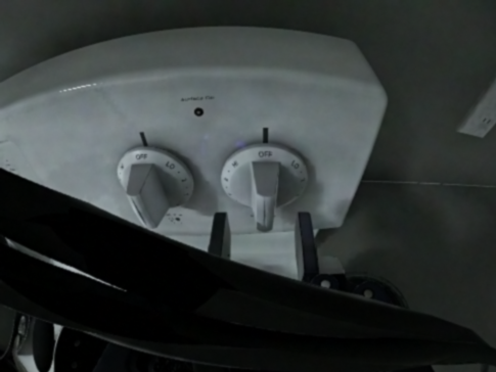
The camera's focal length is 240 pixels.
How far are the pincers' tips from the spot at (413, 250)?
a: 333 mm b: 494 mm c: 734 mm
a
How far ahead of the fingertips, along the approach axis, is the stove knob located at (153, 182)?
14 mm
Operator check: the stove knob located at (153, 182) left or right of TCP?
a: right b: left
b
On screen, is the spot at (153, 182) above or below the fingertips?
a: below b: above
b
